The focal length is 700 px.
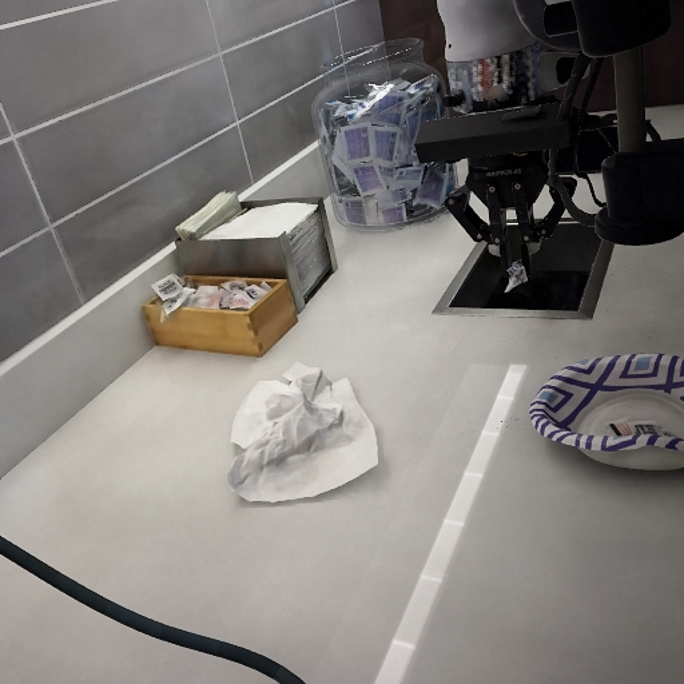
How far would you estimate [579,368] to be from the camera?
2.060 ft

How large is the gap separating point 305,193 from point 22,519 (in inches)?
30.47

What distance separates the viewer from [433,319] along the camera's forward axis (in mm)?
842

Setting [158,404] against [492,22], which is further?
[158,404]

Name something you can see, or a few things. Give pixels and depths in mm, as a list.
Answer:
- metal napkin holder (270, 266): 904 mm
- patterned dish (612, 380): 622 mm
- napkins (221, 213): 991 mm
- crumpled white paper (327, 432): 670 mm
- cord (259, 665): 403 mm

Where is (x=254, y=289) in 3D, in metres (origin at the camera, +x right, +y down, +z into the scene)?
(-0.110, -0.066, 0.878)

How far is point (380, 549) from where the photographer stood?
0.55 m

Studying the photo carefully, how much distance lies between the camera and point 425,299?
891 mm

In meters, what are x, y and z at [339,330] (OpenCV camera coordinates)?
(-0.002, -0.014, 0.868)

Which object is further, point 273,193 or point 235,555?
point 273,193

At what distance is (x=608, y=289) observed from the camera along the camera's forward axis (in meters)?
0.82

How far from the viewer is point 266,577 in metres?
0.55

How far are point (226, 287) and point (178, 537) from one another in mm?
385

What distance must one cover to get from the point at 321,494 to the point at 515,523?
16.9cm

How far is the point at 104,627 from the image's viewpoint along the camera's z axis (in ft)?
1.76

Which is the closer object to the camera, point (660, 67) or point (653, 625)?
point (653, 625)

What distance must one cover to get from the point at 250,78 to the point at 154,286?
432 millimetres

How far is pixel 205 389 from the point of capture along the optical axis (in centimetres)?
81.4
